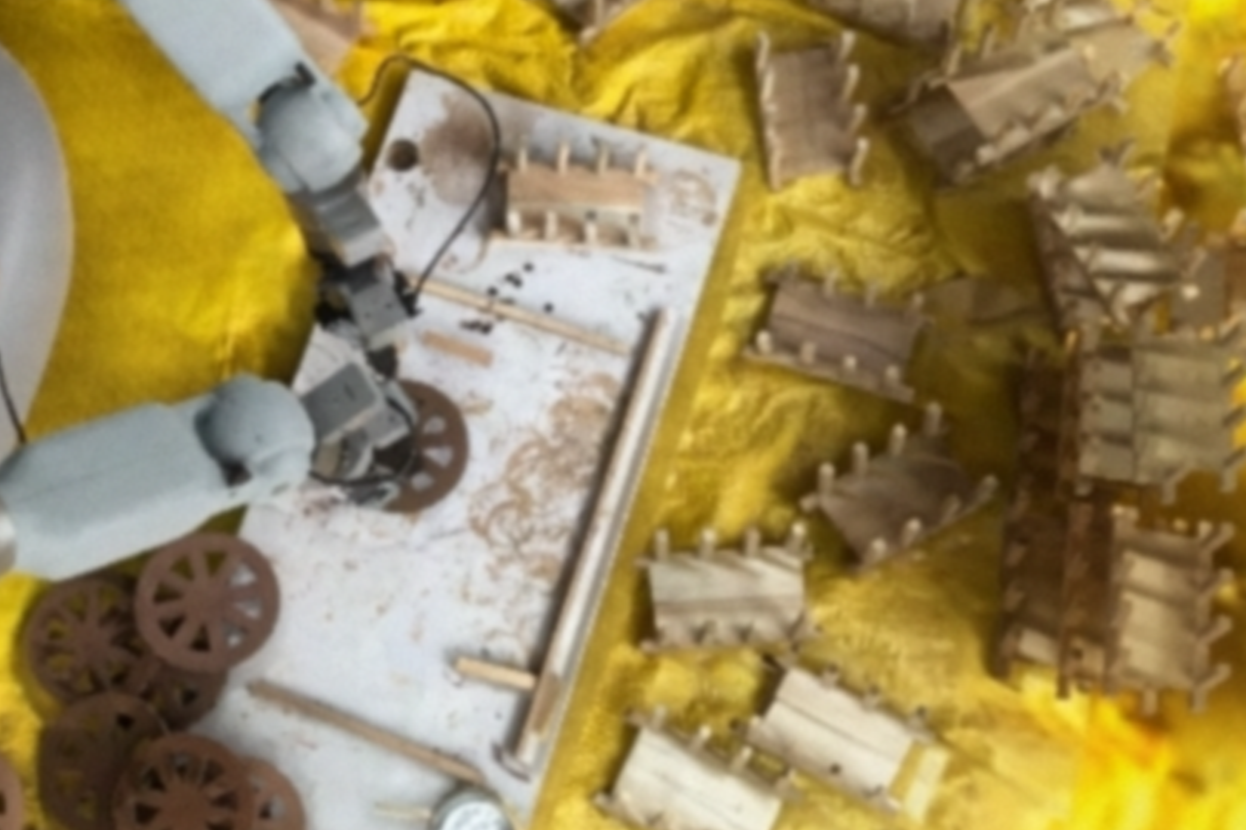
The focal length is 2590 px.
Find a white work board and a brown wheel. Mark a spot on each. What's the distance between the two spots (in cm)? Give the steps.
White work board: pixel (361, 650), depth: about 233.3 cm
Brown wheel: pixel (96, 625), depth: about 235.8 cm
Difference in the image plane: about 24.1 cm
Depth difference = 235.8 - 233.3 = 2.5 cm
Total distance = sqrt(difference in the image plane^2 + depth difference^2) = sqrt(24.1^2 + 2.5^2) = 24.2 cm
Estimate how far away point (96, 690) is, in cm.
233.1
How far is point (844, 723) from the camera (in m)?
2.280
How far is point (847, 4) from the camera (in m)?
2.582
